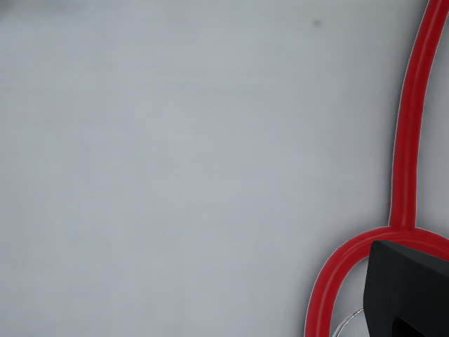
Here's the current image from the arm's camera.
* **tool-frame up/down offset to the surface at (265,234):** 0.050 meters down
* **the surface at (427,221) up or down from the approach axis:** down
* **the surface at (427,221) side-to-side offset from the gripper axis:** 0.099 meters to the right
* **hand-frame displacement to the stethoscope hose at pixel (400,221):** 0.087 meters to the right; 0.042 meters down; 0.091 meters forward
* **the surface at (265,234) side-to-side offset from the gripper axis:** 0.042 meters to the right
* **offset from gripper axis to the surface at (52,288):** 0.033 meters to the left; 0.065 meters down
